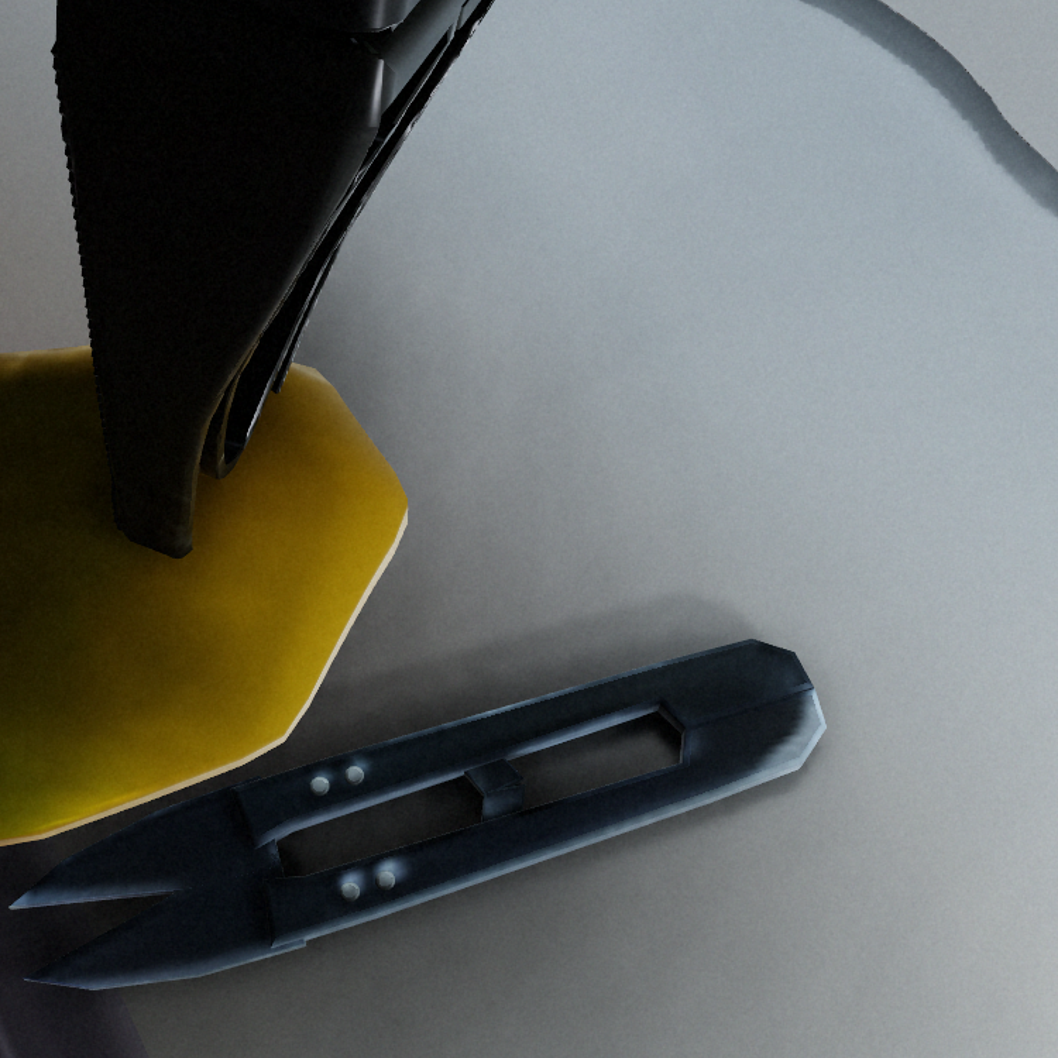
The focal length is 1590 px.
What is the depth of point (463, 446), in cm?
25.3
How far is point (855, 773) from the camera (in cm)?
23.4
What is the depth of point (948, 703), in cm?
24.0
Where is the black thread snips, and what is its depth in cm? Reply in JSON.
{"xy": [202, 924], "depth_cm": 21.5}
